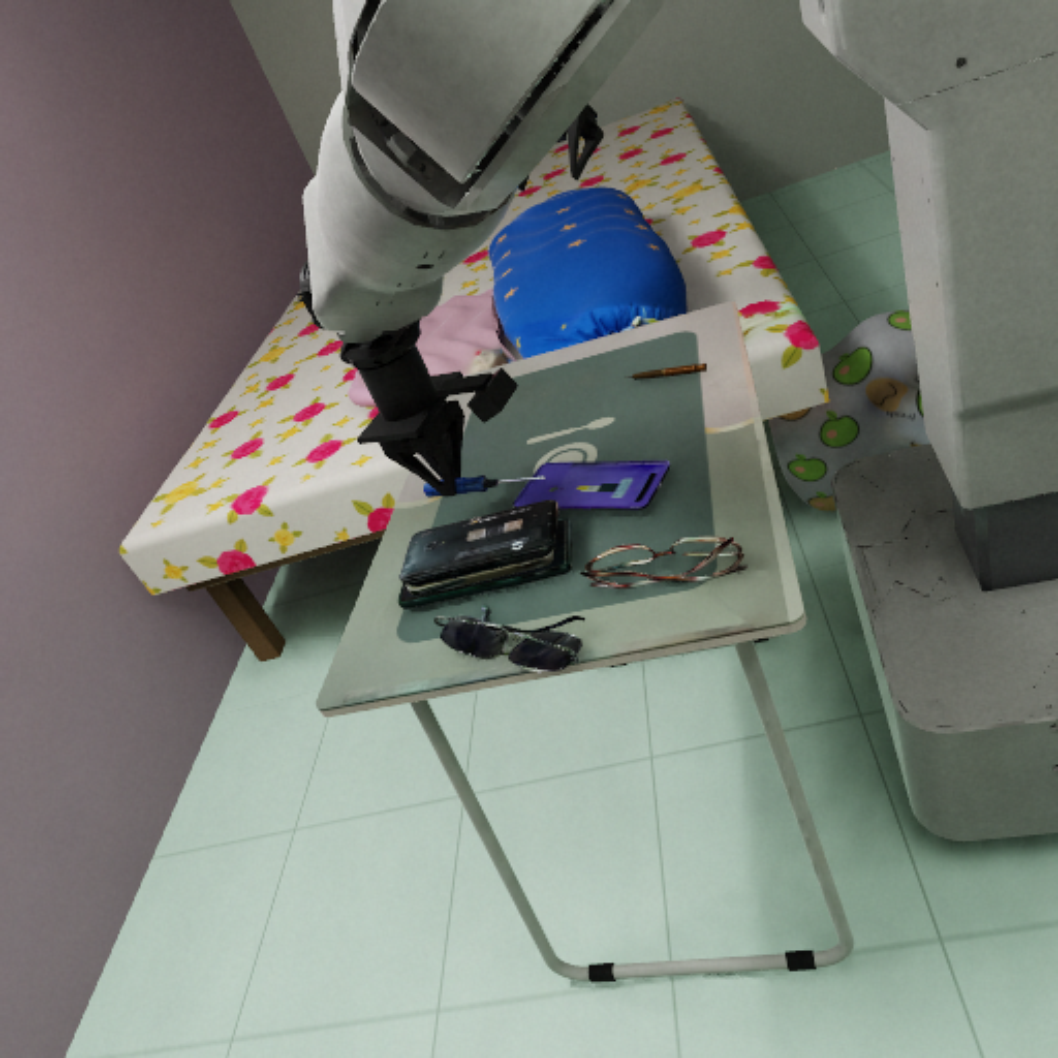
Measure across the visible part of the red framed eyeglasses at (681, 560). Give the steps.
Actual span ≈ 13.1 cm
Edges: (585, 570), (743, 554)
Span in pixels = √((743 - 585)² + (570 - 554)²) = 159 px
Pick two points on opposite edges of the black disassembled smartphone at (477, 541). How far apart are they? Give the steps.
Actual span ≈ 14.7 cm
Edges: (403, 560), (557, 522)
Span in pixels = √((557 - 403)² + (560 - 522)²) = 159 px
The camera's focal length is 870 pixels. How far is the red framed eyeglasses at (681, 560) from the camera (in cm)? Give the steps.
Depth = focal length × actual span / span in pixels = 870 × 13.1 / 159 = 71.7 cm
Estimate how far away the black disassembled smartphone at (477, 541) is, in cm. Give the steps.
Depth = focal length × actual span / span in pixels = 870 × 14.7 / 159 = 80.4 cm
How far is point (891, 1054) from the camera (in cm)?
87.0
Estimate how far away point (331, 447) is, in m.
1.541
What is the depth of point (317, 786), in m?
1.466
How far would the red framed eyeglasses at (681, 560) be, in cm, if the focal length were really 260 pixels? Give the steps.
Depth = focal length × actual span / span in pixels = 260 × 13.1 / 159 = 21.4 cm
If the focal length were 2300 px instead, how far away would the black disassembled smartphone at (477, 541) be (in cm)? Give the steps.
Depth = focal length × actual span / span in pixels = 2300 × 14.7 / 159 = 212.6 cm
